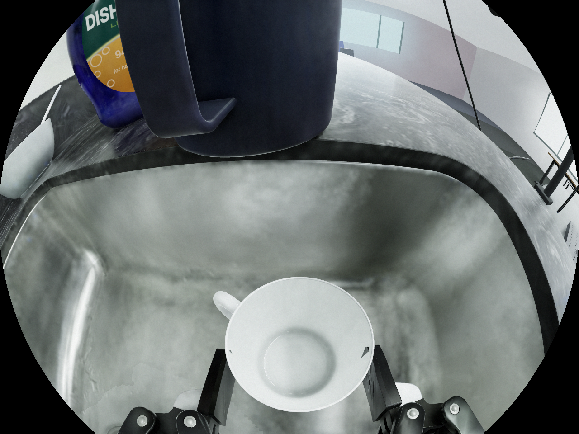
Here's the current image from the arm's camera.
**Question:** the depth at the white cup at <281, 336>? Use cm. Roughly is fine.
**Answer:** About 15 centimeters.

**Question:** What's the camera's distance to point <471, 292>? Use cm. Roughly is fine.
**Answer:** About 9 centimeters.

**Question:** Out of point <231, 201> and point <264, 129>, which is closer in?
**Answer:** Point <264, 129>.

**Question:** Point <193, 170> — depth? Use cm. Roughly is fine.
**Answer:** About 10 centimeters.

**Question:** How far away does point <290, 394> sit from the point where this was shot? Use cm. Roughly is fine.
**Answer:** About 11 centimeters.

**Question:** What is the distance between point <193, 170> and the white cup at <281, 336>, measured point to point? Use cm. Roughly is fine.
**Answer:** About 14 centimeters.

**Question:** Point <410, 170> is how far from the camera? Use cm. Roughly is fine.
**Answer:** About 10 centimeters.

**Question:** What's the length of the vector from point <471, 292> to point <231, 201>? Use cm. Roughly is fine.
**Answer:** About 17 centimeters.

